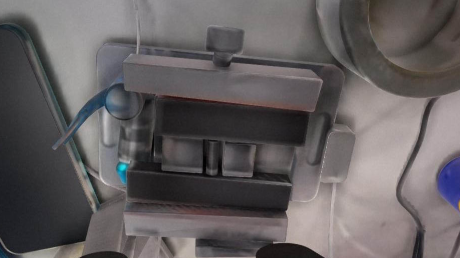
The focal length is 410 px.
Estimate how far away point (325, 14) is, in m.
0.24
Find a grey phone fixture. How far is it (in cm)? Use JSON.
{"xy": [216, 141], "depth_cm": 23.9}
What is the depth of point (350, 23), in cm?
21.6
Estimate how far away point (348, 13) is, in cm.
21.3
